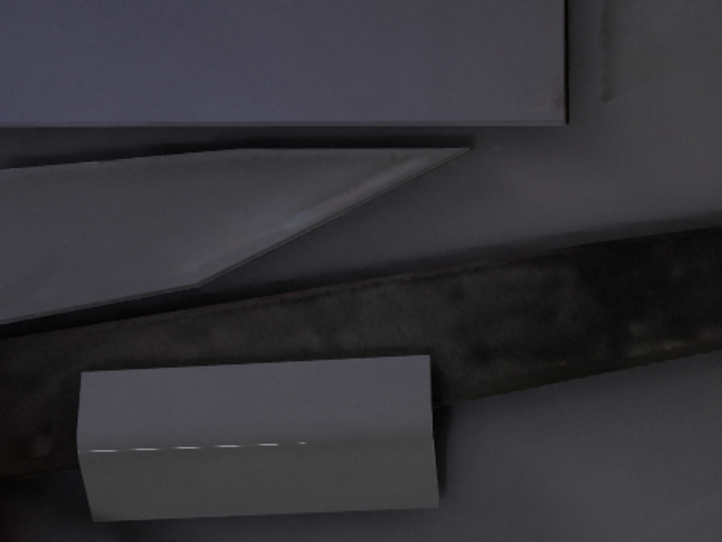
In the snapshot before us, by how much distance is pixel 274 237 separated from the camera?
11.47 inches

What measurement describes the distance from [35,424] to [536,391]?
0.075m

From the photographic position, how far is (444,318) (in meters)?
0.287

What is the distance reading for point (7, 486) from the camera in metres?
0.295

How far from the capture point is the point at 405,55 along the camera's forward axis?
29.2 cm

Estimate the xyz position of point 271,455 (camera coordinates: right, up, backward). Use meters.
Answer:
(-0.013, -0.027, -0.282)

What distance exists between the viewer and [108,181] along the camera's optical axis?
295mm

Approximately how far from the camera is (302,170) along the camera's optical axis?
11.50 inches

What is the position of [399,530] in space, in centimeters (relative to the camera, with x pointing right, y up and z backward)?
(0.6, -3.9, -28.9)

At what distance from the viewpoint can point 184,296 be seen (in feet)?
0.971

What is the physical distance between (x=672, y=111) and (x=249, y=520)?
0.089m

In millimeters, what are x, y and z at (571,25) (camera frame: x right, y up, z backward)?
(32, 37, -295)

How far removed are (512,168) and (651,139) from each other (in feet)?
0.070

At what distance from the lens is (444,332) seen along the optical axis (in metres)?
0.286

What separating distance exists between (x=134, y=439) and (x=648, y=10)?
101 millimetres

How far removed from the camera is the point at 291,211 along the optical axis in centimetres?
29.2

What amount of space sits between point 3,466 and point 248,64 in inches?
2.80
